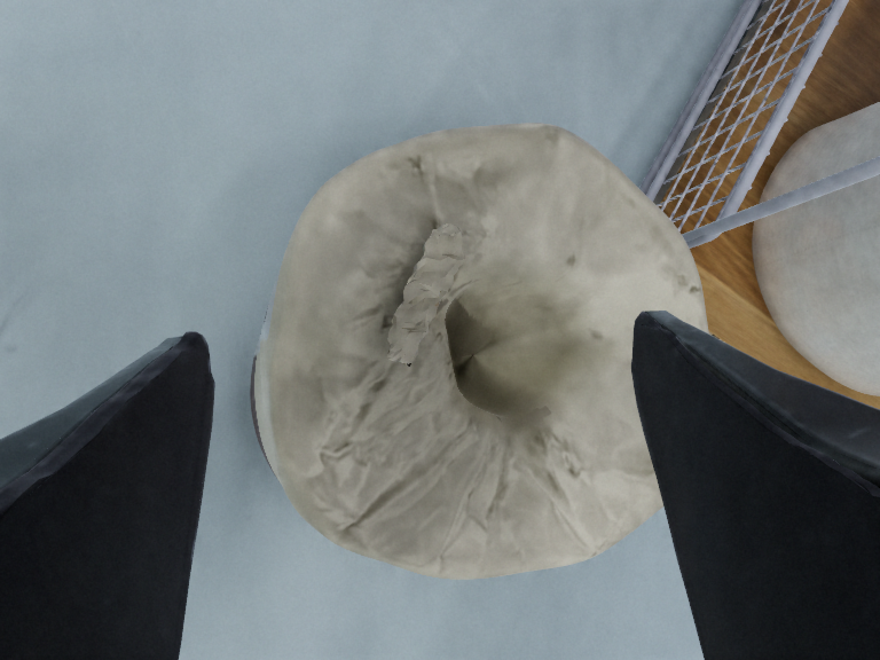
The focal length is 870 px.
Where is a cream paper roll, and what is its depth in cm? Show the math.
Position in the image: (496, 444)
Endpoints: (420, 574), (539, 122)
Apparent span = √((539 − 420)² + (574 − 122)²) = 467 px
Real span ≈ 11.0 cm
Distance from the camera = focal length × real span / apparent span = 870 × 11.0 / 467 = 20.5 cm
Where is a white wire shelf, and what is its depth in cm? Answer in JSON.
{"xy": [668, 148], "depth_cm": 34.9}
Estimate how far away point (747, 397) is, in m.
0.106
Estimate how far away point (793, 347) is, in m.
0.343
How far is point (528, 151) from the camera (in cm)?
20.7
